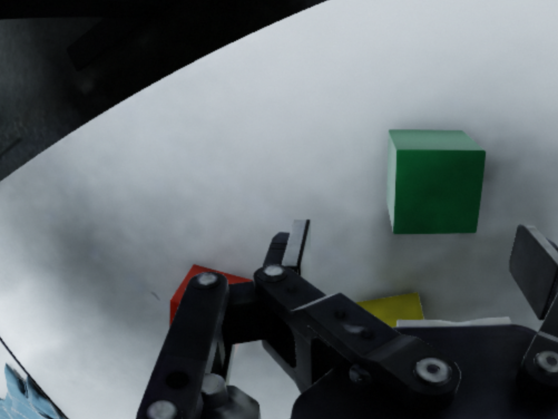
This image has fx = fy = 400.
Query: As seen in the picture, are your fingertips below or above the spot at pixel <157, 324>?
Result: above
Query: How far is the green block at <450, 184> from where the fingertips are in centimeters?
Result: 5.6
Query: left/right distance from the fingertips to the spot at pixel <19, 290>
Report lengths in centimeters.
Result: left 36.5
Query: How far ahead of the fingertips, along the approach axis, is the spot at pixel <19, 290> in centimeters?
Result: 10.3
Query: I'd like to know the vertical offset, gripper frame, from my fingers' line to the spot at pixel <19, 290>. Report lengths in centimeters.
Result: down 14.8
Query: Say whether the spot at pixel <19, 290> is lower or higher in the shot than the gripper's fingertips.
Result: lower
